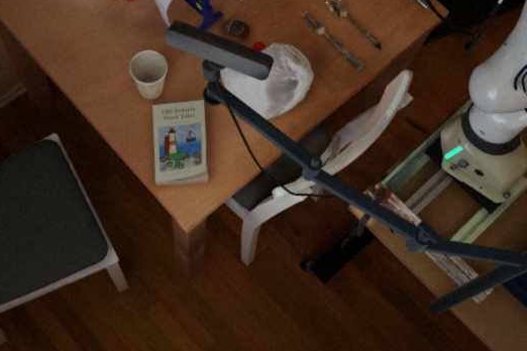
**Question:** How wide should I open the fingers to get around the paper cup? In metres, please. No need to be exact. Digits only.
**Answer:** 0.1

**Question:** how far is it the paper cup at (147,71) to the silver fork at (320,30)
In metres, please. No need to be exact. Digits only.
**Answer:** 0.5

**Question:** Compute the depth of the silver fork at (320,30) in camera coordinates. In metres, please. No need to be exact. Digits only.
**Answer:** 1.8

